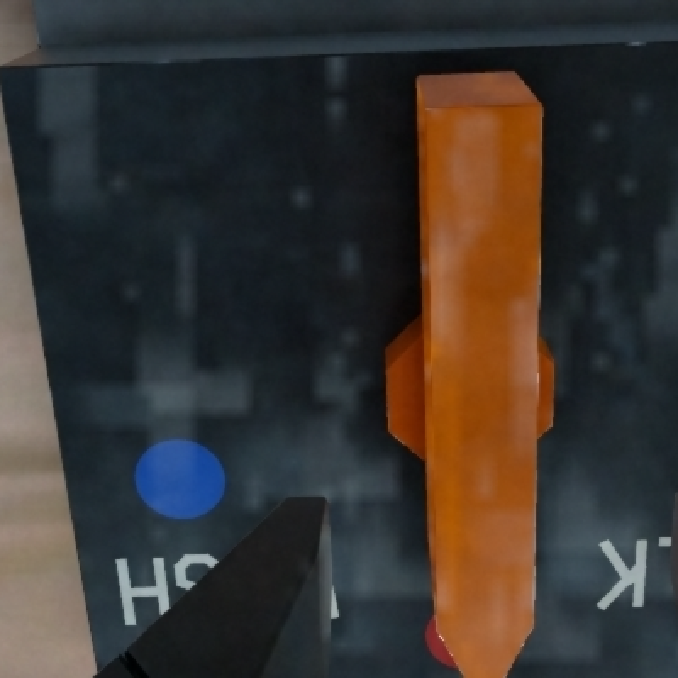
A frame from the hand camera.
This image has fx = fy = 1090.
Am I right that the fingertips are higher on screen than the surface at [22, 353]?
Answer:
No.
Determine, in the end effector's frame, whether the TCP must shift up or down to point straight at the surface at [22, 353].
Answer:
Shift down.
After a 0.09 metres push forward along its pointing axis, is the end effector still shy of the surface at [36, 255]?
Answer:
no
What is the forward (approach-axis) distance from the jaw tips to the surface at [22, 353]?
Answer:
78 millimetres.
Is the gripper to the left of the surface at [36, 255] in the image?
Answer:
no
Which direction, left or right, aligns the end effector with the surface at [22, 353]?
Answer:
I'd say left.
